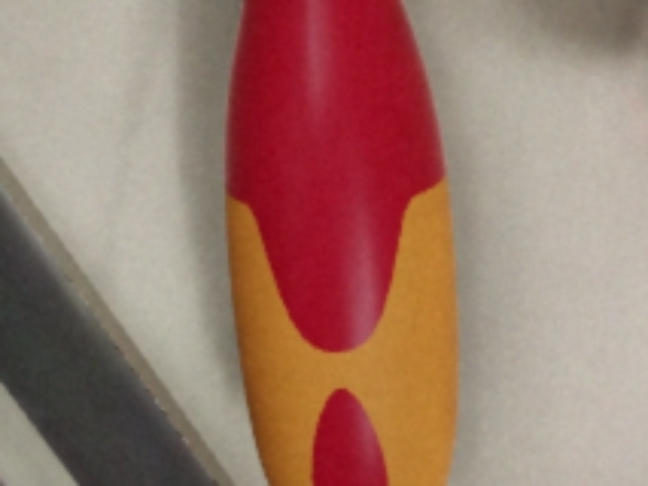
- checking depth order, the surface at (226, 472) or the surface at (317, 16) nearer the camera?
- The surface at (317, 16)
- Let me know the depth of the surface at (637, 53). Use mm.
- 260 mm
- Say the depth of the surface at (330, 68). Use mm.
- 234 mm
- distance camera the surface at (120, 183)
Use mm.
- 268 mm
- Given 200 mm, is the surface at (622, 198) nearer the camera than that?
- No
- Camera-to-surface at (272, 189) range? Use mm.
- 239 mm
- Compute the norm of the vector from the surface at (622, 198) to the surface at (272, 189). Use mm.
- 54 mm
